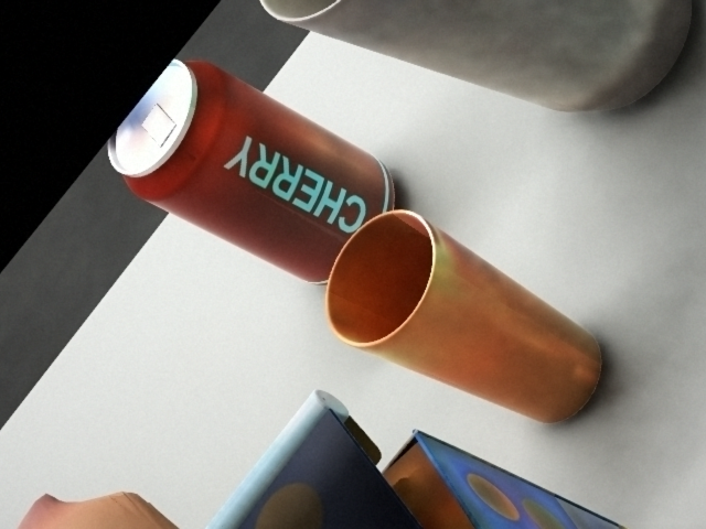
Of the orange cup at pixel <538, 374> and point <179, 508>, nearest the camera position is the orange cup at pixel <538, 374>.
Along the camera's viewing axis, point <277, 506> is 0.71 m out.
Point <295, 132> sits 1.01 m from the camera.
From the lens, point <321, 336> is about 1.06 m away.
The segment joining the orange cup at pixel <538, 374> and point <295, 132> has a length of 0.18 m.
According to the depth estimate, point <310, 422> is 0.71 m from the camera.
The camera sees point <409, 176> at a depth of 1.06 m.
